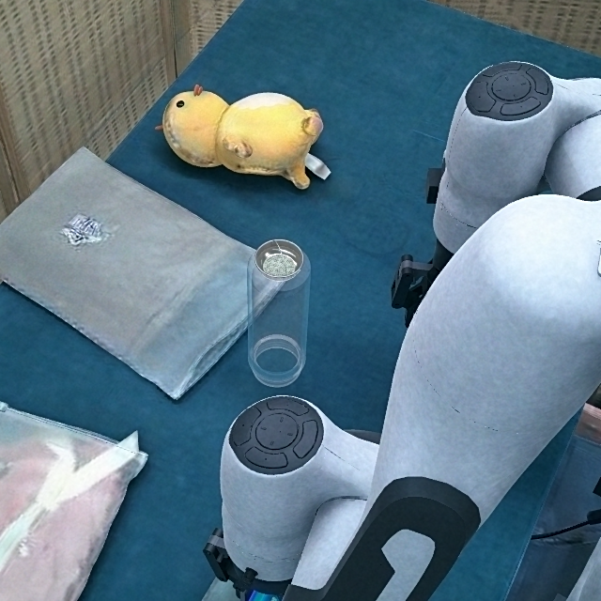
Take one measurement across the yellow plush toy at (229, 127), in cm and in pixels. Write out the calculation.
Actual size ≈ 19.7 cm
Edge pixels: (164, 113), (310, 146)
Size in pixels = sqrt((310 - 164)^2 + (146 - 113)^2) = 150 px
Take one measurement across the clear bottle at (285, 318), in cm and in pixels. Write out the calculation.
Actual size ≈ 6.5 cm
Edge pixels: (247, 318), (307, 318)
Size in pixels = 307 - 247 = 60 px
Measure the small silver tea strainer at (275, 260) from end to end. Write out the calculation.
Actual size ≈ 5.1 cm
Edge pixels: (254, 260), (304, 260)
Size in pixels = 304 - 254 = 50 px
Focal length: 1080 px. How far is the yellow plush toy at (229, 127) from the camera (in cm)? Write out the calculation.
Distance = focal length * actual size / size in pixels = 1080 * 19.7 / 150 = 141.8 cm
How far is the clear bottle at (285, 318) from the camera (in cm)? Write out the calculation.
Distance = focal length * actual size / size in pixels = 1080 * 6.5 / 60 = 117.0 cm
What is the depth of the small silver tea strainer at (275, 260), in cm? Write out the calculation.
Distance = focal length * actual size / size in pixels = 1080 * 5.1 / 50 = 110.2 cm
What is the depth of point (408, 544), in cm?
65.8
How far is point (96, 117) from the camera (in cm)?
203.0
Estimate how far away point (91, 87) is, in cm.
197.3
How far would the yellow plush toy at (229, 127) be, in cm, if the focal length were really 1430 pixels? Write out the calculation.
Distance = focal length * actual size / size in pixels = 1430 * 19.7 / 150 = 187.8 cm
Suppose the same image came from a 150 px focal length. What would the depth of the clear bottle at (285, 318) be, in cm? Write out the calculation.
Distance = focal length * actual size / size in pixels = 150 * 6.5 / 60 = 16.2 cm
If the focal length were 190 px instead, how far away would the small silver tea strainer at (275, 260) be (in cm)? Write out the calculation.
Distance = focal length * actual size / size in pixels = 190 * 5.1 / 50 = 19.4 cm
